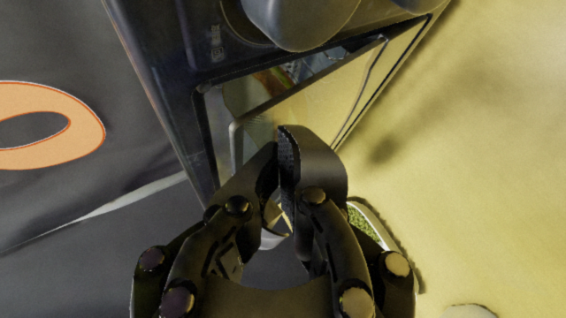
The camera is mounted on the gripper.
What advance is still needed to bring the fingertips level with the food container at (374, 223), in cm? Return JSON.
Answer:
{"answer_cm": 6.3}
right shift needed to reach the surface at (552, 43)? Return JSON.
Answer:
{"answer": true}
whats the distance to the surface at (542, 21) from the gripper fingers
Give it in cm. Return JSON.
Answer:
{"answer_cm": 15.9}
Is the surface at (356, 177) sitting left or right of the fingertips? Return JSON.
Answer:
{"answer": "right"}
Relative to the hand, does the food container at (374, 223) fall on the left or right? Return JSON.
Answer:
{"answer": "right"}
